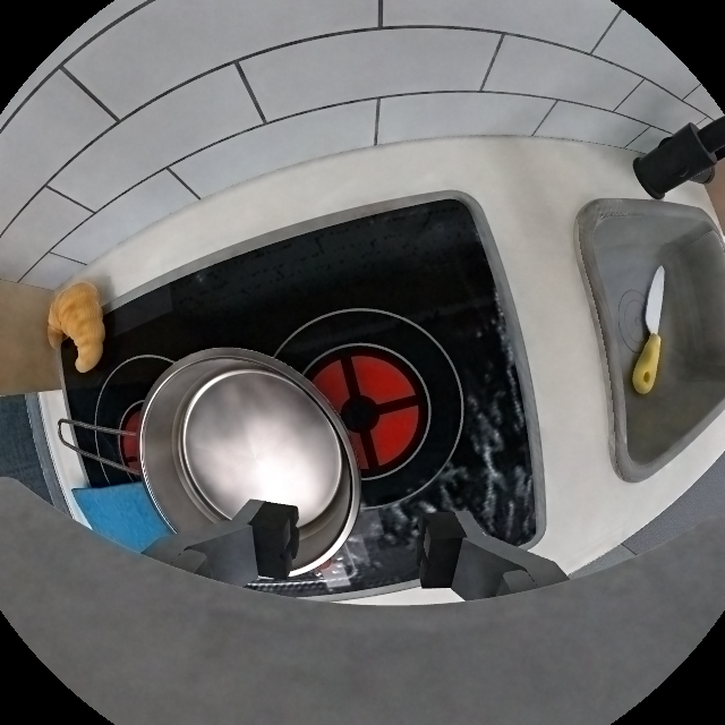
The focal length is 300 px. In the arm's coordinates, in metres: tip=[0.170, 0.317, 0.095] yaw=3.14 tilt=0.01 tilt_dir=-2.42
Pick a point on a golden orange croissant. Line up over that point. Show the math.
Golden orange croissant: pixel (83, 329)
Spot straight below the gripper: (359, 504)
Gap right in the image ~ -0.151 m
Gap up in the image ~ 0.062 m
Image right, in the arm's axes = (cos(yaw), sin(yaw)) = (cos(3.14), sin(3.14)) = (-1.000, 0.002)
Image up, in the arm's axes = (-sin(yaw), cos(yaw)) = (-0.002, -1.000)
Move = gap right * image right + gap up * image up = -0.151 * (-1.000, 0.002) + 0.062 * (-0.002, -1.000) = (0.151, -0.062) m
New position = tip + move = (0.170, 0.317) + (0.151, -0.062) = (0.321, 0.255) m
Distance to move = sqrt(0.151**2 + (-0.062)**2) = 0.163 m
Lined up before the move (within 0.02 m)? 0.163 >= 0.02, so no
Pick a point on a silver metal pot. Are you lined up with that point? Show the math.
Silver metal pot: pixel (221, 454)
Spot straight below the gripper: (359, 504)
Gap right in the image ~ -0.067 m
Gap up in the image ~ 0.004 m
Image right, in the arm's axes = (cos(yaw), sin(yaw)) = (cos(3.14), sin(3.14)) = (-1.000, 0.002)
Image up, in the arm's axes = (-sin(yaw), cos(yaw)) = (-0.002, -1.000)
Move = gap right * image right + gap up * image up = -0.067 * (-1.000, 0.002) + 0.004 * (-0.002, -1.000) = (0.067, -0.004) m
New position = tip + move = (0.170, 0.317) + (0.067, -0.004) = (0.237, 0.313) m
Distance to move = sqrt(0.067**2 + (-0.004)**2) = 0.067 m
Lined up (within 0.02 m)? 0.067 >= 0.02, so no
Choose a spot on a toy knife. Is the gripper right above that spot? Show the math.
Toy knife: pixel (650, 355)
Spot straight below the gripper: (359, 504)
Gap right in the image ~ 0.251 m
Gap up in the image ~ 0.067 m
Image right, in the arm's axes = (cos(yaw), sin(yaw)) = (cos(3.14), sin(3.14)) = (-1.000, 0.002)
Image up, in the arm's axes = (-sin(yaw), cos(yaw)) = (-0.002, -1.000)
Move = gap right * image right + gap up * image up = 0.251 * (-1.000, 0.002) + 0.067 * (-0.002, -1.000) = (-0.251, -0.066) m
New position = tip + move = (0.170, 0.317) + (-0.251, -0.066) = (-0.081, 0.251) m
Distance to move = sqrt((-0.251)**2 + (-0.066)**2) = 0.260 m
Lined up (within 0.02 m)? 0.260 >= 0.02, so no
